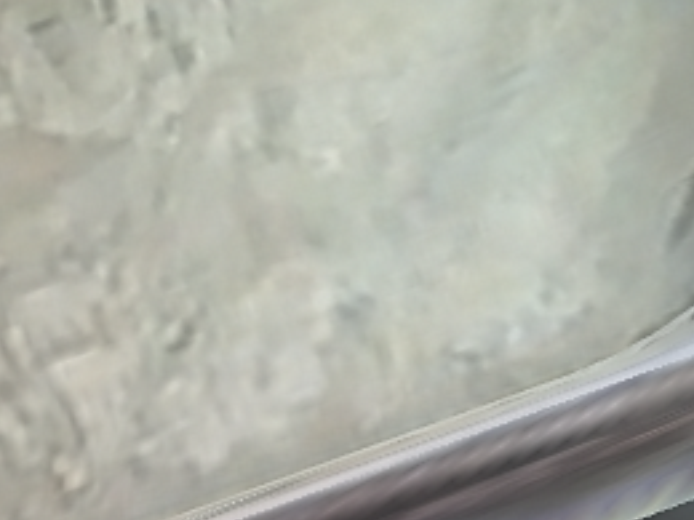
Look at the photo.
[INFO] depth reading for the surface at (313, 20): 9.4 inches.
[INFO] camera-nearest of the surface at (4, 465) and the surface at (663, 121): The surface at (663, 121).
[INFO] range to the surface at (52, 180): 9.7 inches.
